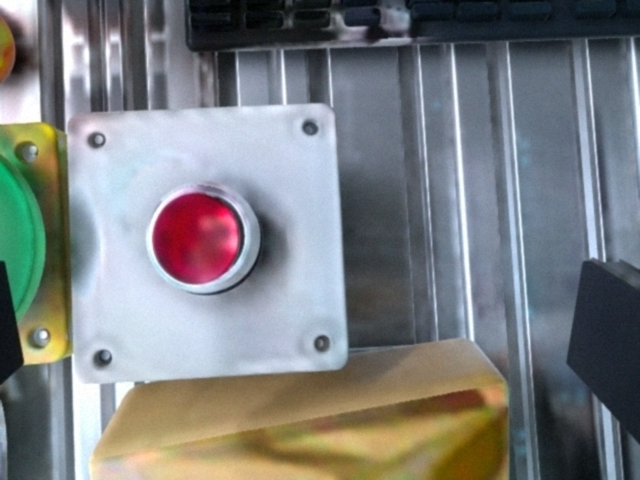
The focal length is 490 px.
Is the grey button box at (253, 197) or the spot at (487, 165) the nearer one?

the grey button box at (253, 197)

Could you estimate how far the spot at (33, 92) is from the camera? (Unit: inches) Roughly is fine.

8 in

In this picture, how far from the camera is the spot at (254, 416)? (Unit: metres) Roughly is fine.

0.14 m

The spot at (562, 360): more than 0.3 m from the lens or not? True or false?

false

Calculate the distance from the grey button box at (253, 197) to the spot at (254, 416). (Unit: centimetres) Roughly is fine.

6 cm

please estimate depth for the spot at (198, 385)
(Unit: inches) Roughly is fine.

7 in

